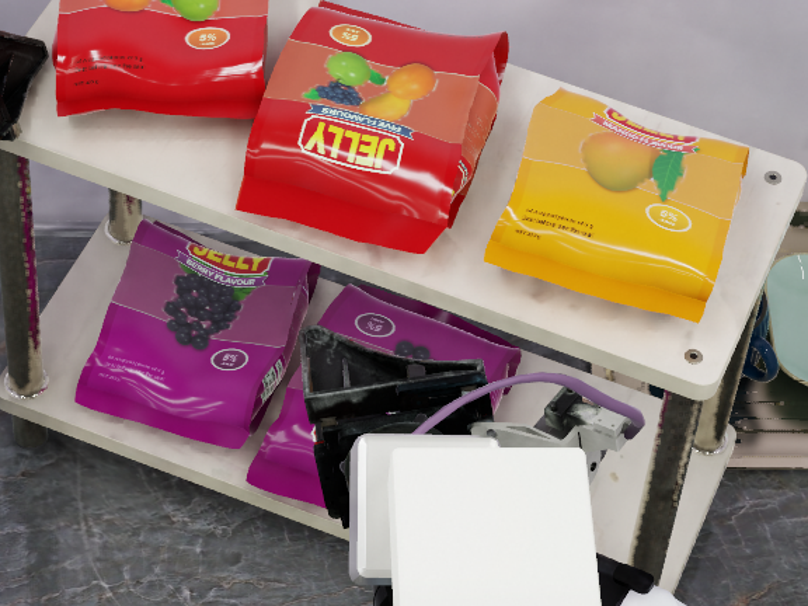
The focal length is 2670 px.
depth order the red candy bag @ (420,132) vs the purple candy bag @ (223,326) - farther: The purple candy bag
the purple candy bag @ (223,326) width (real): 13 cm
